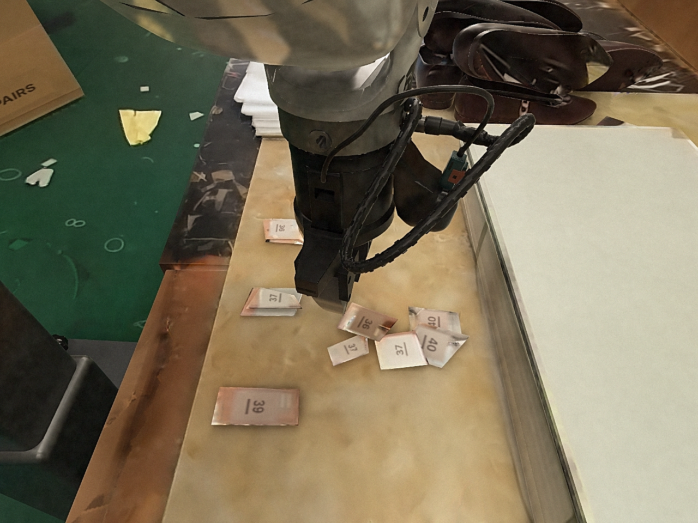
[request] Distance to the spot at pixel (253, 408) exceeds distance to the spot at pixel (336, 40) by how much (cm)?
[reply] 25.6 cm
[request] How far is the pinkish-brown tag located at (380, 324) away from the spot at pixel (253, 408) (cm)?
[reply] 13.7 cm
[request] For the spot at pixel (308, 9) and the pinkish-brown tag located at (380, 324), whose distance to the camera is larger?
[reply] the pinkish-brown tag located at (380, 324)
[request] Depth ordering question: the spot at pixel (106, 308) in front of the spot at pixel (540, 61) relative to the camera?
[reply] no
